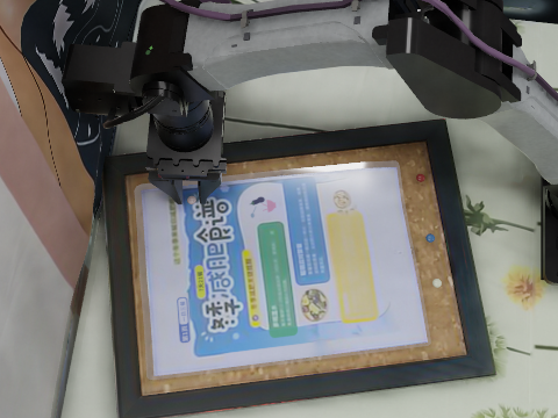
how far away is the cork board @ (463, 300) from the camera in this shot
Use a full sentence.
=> The z-distance from the camera to the cork board @ (463, 300) is 1033 mm.
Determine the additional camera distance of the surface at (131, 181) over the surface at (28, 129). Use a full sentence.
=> How much farther the surface at (131, 181) is than the surface at (28, 129) from the camera: 338 mm.
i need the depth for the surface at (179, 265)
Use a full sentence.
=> From the viewpoint of this photo, the surface at (179, 265) is 1050 mm away.
